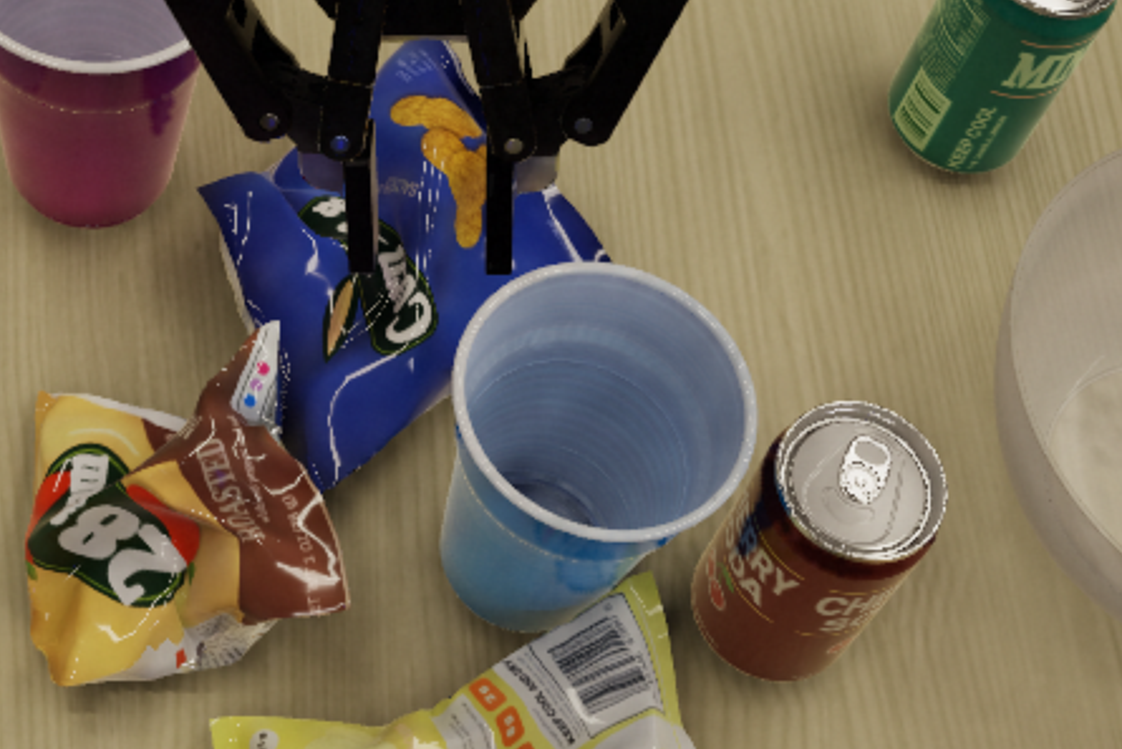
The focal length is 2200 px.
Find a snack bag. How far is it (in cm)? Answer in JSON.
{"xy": [208, 533], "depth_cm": 68.0}
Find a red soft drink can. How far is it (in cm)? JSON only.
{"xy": [803, 515], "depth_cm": 65.7}
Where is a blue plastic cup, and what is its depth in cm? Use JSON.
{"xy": [603, 440], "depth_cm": 72.9}
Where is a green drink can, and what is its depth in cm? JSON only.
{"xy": [997, 31], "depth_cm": 78.0}
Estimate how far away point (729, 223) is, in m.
0.828
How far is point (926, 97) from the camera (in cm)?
82.7
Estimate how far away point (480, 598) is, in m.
0.715
